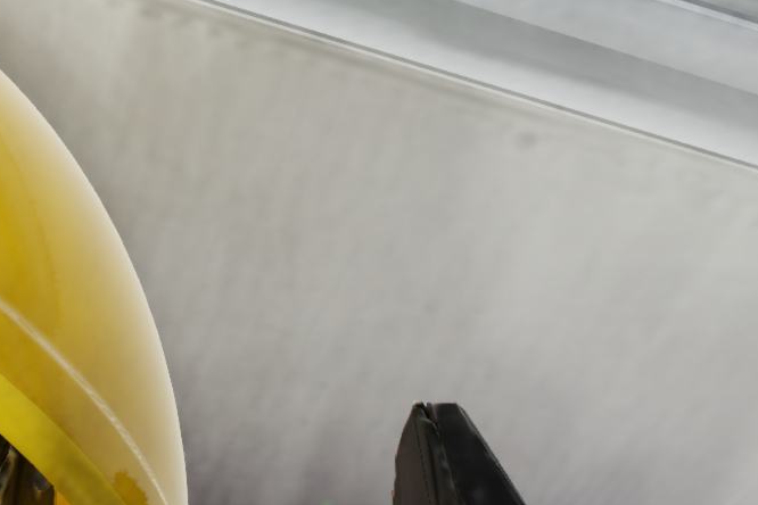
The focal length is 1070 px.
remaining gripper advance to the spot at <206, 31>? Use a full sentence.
The axial distance from the jaws to the spot at <206, 31> is 3.6 cm.

